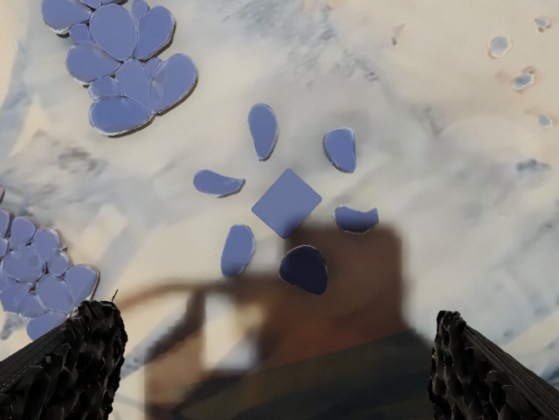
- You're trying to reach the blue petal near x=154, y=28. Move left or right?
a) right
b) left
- b) left
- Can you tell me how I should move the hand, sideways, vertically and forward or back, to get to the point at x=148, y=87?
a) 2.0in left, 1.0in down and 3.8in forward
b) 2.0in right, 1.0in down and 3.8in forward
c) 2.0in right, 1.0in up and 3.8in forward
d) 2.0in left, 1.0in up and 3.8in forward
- d) 2.0in left, 1.0in up and 3.8in forward
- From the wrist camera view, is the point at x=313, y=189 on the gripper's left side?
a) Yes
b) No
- b) No
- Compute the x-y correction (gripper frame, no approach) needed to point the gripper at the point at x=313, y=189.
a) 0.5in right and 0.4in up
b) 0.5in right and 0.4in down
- b) 0.5in right and 0.4in down
